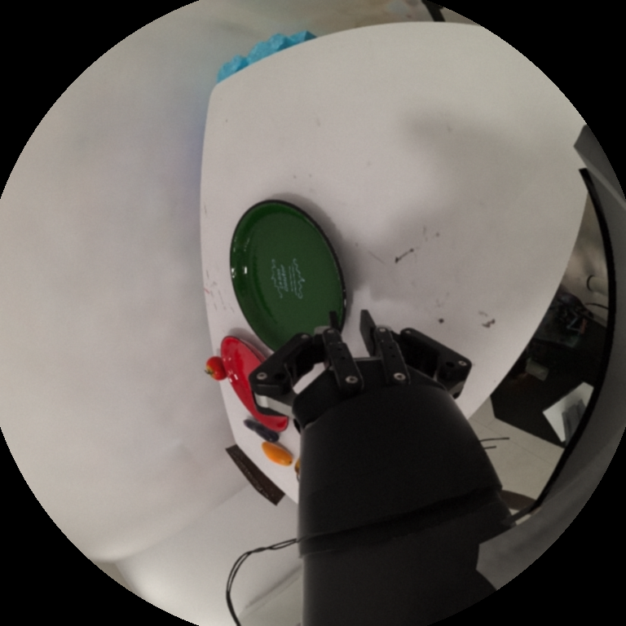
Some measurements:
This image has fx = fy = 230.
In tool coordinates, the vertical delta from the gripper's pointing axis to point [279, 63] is three hundred thirty-seven millimetres up.
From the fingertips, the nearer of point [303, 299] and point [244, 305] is point [303, 299].
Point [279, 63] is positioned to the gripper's left.
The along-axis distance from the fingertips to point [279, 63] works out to one hundred twenty-five millimetres.
